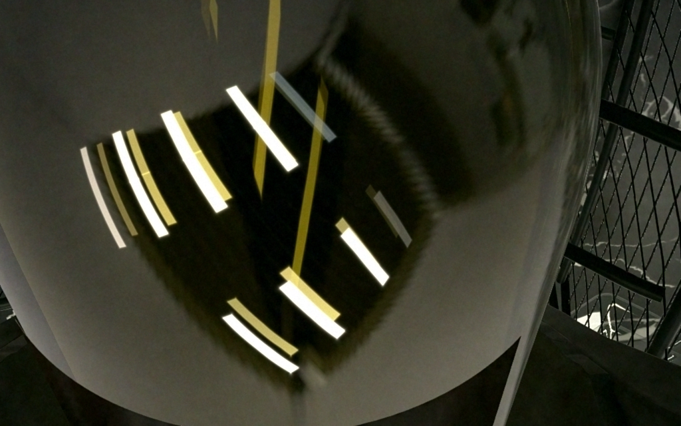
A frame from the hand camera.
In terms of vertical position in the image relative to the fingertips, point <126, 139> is further up.
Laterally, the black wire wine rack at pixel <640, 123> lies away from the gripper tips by 65 mm to the right.
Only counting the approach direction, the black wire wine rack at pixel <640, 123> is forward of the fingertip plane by 18 mm.
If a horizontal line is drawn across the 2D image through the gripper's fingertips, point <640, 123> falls above it.
